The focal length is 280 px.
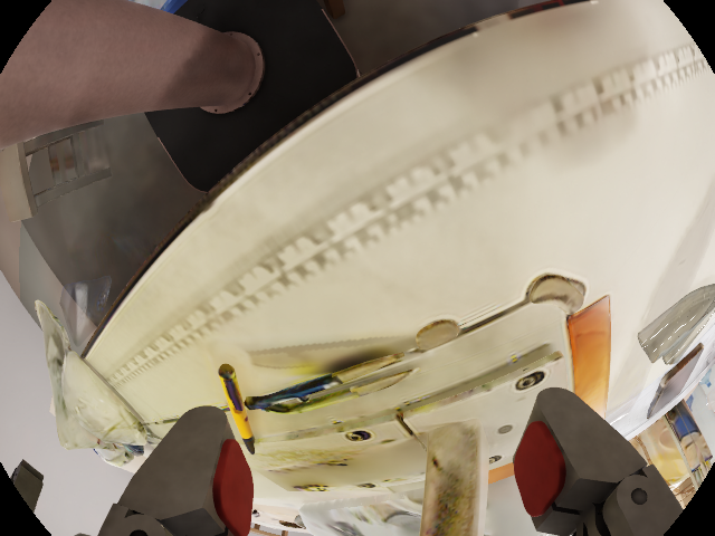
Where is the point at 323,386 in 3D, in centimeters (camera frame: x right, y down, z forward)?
(-1.9, 6.6, 14.4)

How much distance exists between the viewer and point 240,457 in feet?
0.25

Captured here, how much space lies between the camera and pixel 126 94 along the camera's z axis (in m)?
0.19

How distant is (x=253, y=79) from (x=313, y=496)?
2.310 feet

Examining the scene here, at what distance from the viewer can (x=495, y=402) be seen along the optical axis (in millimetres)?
136

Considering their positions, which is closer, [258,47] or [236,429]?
[236,429]

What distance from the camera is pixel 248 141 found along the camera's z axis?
1.770ft

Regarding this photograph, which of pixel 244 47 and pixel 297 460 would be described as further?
pixel 244 47

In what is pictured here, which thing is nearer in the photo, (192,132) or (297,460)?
(297,460)

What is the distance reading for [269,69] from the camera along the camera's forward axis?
1.501ft

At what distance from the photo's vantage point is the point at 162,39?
0.615 ft

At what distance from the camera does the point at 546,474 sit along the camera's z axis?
5.5 centimetres

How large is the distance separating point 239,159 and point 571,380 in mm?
669

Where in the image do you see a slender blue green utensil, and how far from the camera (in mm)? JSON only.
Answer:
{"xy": [326, 400], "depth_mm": 152}

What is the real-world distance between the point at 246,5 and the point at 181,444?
0.71 meters

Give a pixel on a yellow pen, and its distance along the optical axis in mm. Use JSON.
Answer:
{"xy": [228, 379], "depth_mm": 145}

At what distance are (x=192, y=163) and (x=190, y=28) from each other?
0.38 metres

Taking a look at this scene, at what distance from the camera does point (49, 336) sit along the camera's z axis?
7.70 inches

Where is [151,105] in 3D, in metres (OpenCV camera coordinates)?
(-0.276, -0.218, 0.258)
